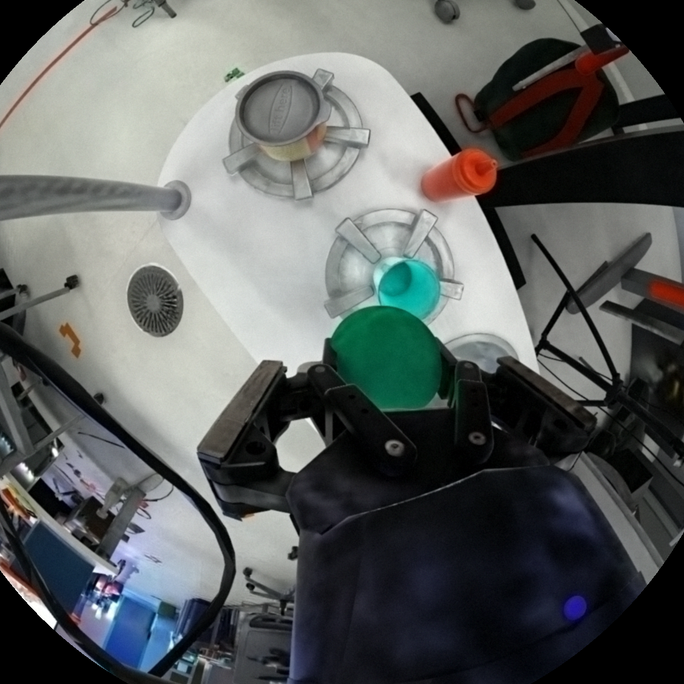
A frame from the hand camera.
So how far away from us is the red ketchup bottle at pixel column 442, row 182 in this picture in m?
Around 0.191 m
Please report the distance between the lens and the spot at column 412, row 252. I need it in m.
Around 0.244 m
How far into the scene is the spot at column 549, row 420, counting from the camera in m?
Around 0.081 m
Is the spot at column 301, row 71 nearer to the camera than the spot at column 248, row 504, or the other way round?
The spot at column 248, row 504
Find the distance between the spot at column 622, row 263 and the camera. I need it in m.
Around 0.644 m
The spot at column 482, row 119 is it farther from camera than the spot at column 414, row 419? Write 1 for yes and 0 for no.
1
